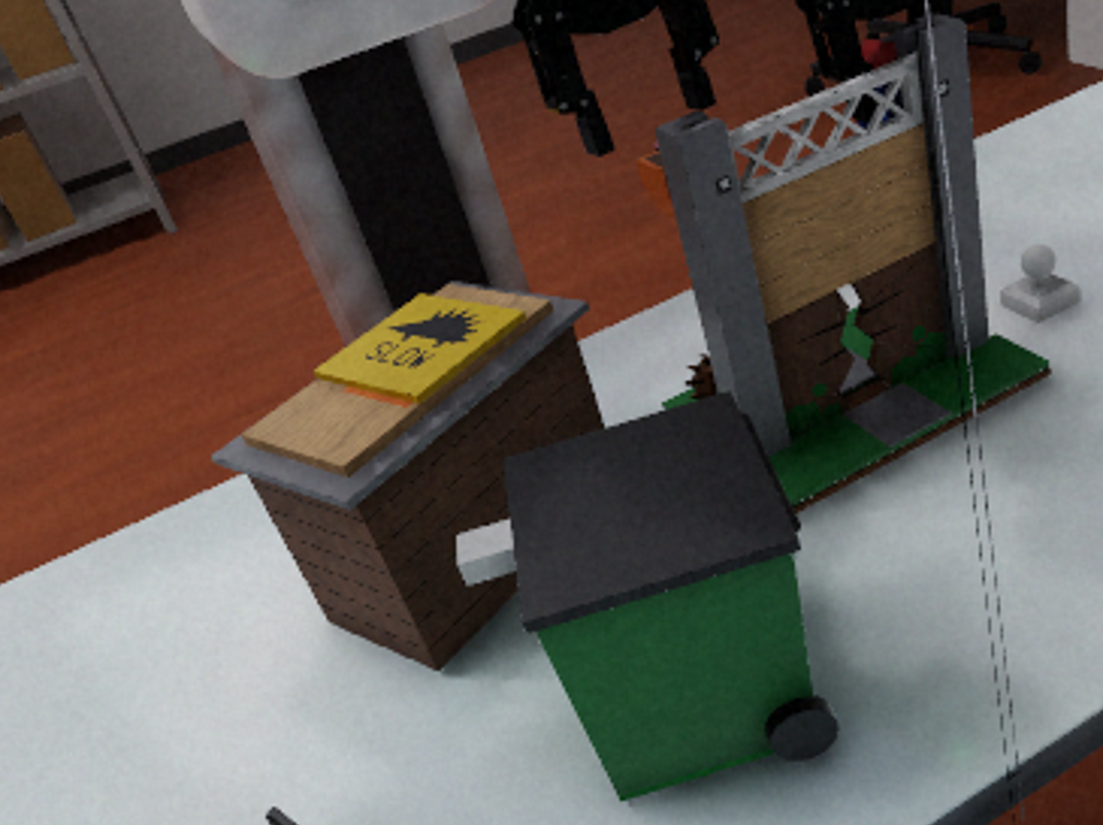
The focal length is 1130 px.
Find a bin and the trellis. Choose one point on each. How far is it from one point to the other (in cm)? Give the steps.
Bin: at (663, 539), depth ≈ 43.5 cm
Trellis: at (766, 128), depth ≈ 56.5 cm
Gap in the image plane ≈ 19.8 cm
Depth gap = 56.5 − 43.5 = 13.0 cm
Distance = √(gap in the image plane² + depth gap²) = √(19.8² + 13.0²) = 23.7 cm
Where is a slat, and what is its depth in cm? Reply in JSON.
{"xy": [880, 200], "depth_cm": 61.8}
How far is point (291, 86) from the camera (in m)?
0.898
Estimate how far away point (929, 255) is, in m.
0.652
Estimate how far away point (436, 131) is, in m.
0.968
